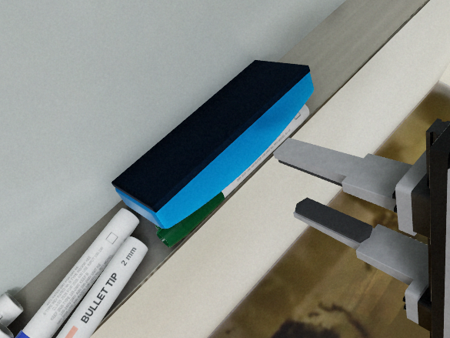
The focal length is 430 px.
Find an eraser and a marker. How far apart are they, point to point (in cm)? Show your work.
Eraser: at (148, 182), depth ≈ 26.7 cm
Marker: at (108, 248), depth ≈ 27.6 cm
Difference across the image ≈ 4.9 cm
Depth difference = 27.6 - 26.7 = 0.9 cm
Distance = sqrt(difference across the image^2 + depth difference^2) = sqrt(4.9^2 + 0.9^2) = 5.0 cm
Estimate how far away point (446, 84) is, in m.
1.36
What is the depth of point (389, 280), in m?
1.08
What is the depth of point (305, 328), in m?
1.04
